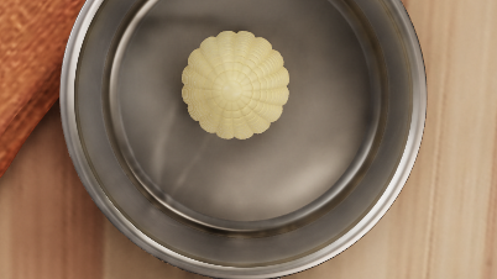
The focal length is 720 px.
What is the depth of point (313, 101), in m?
0.216
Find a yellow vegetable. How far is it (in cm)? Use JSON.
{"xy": [234, 94], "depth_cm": 17.6}
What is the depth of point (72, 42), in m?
0.186
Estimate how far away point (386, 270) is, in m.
0.227
